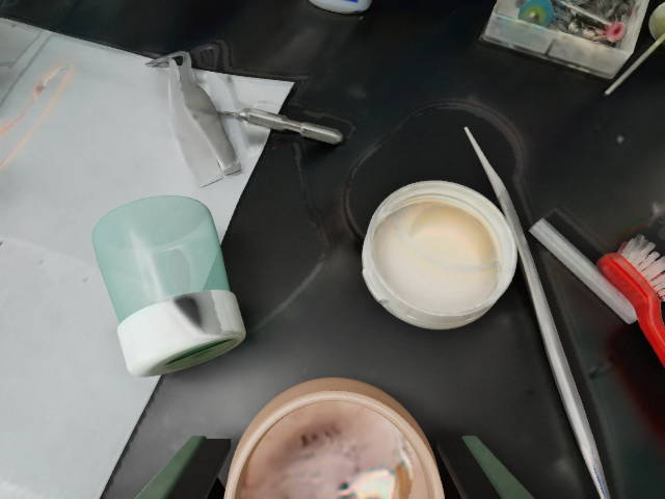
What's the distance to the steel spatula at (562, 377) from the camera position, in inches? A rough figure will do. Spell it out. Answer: Six inches.
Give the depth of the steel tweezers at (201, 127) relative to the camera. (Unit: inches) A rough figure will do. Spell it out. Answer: Eight inches.
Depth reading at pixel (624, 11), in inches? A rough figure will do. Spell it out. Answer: Nine inches.
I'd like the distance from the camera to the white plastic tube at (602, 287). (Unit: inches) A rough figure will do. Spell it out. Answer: Six inches.
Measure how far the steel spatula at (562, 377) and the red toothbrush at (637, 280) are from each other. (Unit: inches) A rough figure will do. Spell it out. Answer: Two inches.
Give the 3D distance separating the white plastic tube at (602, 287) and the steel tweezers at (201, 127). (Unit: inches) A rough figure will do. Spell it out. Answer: Seven inches.
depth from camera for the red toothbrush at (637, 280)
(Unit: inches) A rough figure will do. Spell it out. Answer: Six inches.
